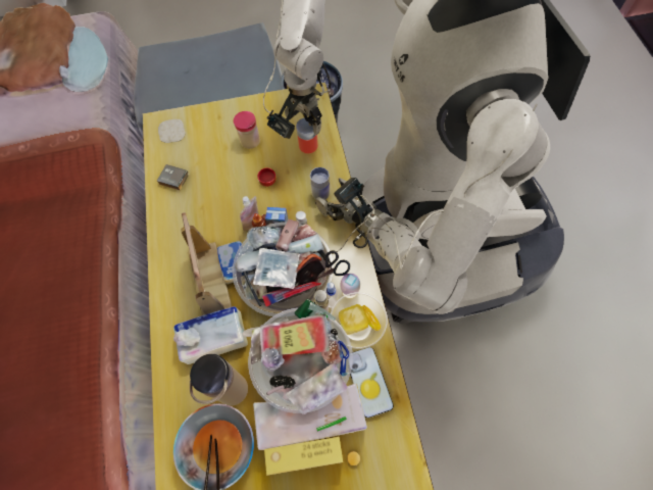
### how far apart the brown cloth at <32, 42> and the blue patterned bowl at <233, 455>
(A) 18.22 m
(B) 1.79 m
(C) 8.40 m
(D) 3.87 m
B

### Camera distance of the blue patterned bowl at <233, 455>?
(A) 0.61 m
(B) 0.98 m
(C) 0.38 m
B

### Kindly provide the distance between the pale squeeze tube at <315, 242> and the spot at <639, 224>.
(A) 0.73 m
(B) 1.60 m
B

